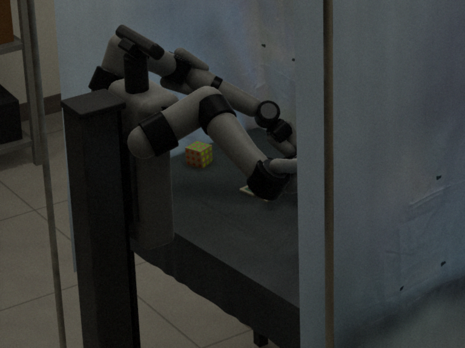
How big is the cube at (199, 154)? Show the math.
Real size ≈ 8.0 cm
Opposite edges: (185, 154), (212, 154)
Size in the image = 212 − 185 = 27 px
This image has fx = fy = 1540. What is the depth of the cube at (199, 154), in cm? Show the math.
Distance = focal length × real size / size in the image = 1540 × 8.0 / 27 = 456.3 cm
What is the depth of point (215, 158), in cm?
456.3
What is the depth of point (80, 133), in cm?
372.5
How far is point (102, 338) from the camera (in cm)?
398.1
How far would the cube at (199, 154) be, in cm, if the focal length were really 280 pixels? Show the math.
Distance = focal length × real size / size in the image = 280 × 8.0 / 27 = 83.0 cm
